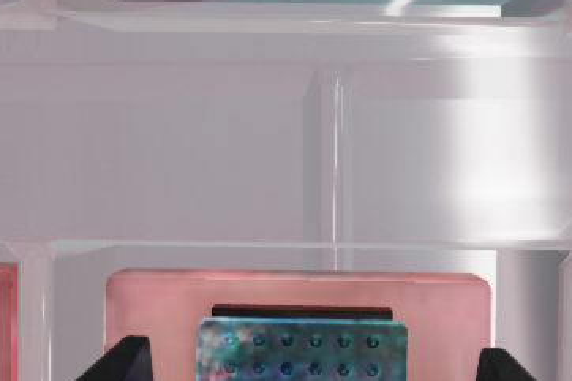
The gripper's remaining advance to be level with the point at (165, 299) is 1.7 cm.
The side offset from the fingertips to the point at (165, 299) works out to 2.2 cm left.
